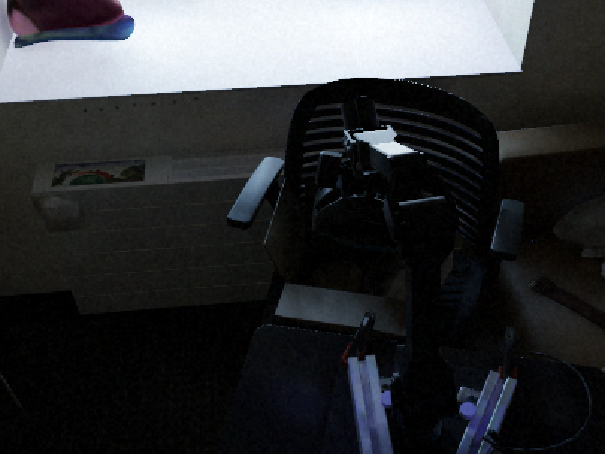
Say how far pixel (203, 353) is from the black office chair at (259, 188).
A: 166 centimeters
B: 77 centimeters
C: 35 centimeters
B: 77 centimeters
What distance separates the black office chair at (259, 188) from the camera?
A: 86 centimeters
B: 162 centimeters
B: 162 centimeters
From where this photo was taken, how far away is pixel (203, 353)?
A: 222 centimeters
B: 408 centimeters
A: 222 centimeters
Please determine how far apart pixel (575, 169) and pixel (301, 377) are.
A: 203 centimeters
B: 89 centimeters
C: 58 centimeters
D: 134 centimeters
B: 89 centimeters
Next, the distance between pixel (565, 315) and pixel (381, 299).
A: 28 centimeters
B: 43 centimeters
B: 43 centimeters
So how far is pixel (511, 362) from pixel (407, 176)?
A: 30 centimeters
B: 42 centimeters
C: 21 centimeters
B: 42 centimeters
